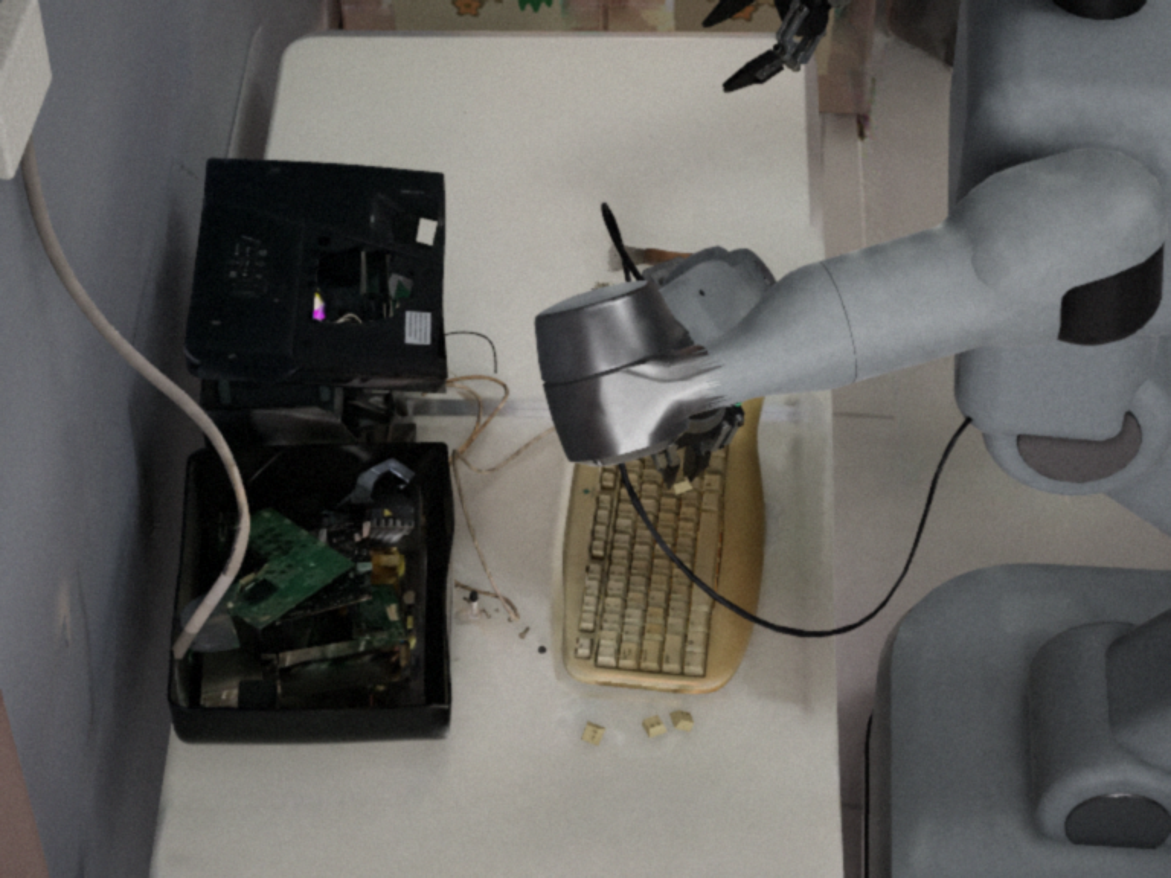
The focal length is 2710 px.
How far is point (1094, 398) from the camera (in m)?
2.14
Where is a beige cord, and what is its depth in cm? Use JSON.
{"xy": [499, 596], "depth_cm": 241.7}
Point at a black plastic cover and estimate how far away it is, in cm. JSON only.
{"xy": [263, 302], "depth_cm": 246.4}
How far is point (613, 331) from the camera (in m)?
1.81
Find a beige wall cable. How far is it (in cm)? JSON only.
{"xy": [75, 293], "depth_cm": 208.8}
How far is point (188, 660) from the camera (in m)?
2.38
